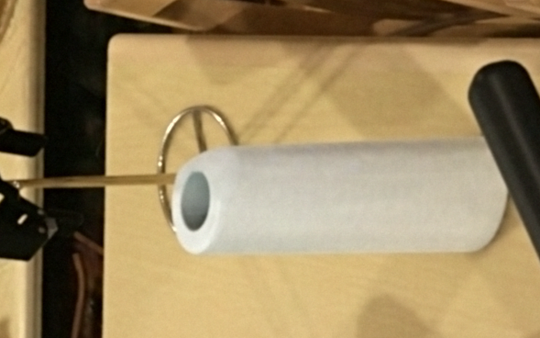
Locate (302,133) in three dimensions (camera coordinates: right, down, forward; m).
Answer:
(0.029, -0.031, 1.850)

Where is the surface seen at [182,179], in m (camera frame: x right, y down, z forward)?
(-0.063, 0.008, 1.504)

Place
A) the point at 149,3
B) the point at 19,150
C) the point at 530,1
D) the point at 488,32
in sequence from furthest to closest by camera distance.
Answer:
the point at 488,32, the point at 149,3, the point at 19,150, the point at 530,1

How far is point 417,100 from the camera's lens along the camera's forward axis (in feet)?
5.664

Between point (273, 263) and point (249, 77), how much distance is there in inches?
6.77

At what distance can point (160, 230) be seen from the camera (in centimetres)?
202.9

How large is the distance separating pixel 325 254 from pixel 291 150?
0.318 meters

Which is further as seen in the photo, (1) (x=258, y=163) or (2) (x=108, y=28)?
(2) (x=108, y=28)

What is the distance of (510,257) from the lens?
1642 millimetres

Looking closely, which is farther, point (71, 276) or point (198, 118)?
point (71, 276)

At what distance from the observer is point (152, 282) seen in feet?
6.699

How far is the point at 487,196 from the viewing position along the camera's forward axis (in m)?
1.625

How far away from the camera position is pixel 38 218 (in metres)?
1.509

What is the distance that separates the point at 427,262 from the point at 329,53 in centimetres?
21.7

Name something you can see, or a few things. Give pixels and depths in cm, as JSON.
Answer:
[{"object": "white paper towel roll", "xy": [401, 197], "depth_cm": 157.0}, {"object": "paper towel holder", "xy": [148, 178], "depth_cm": 190.6}]

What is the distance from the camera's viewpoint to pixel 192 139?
1.985 meters

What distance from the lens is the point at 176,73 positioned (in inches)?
78.89

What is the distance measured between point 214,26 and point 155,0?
0.324 feet
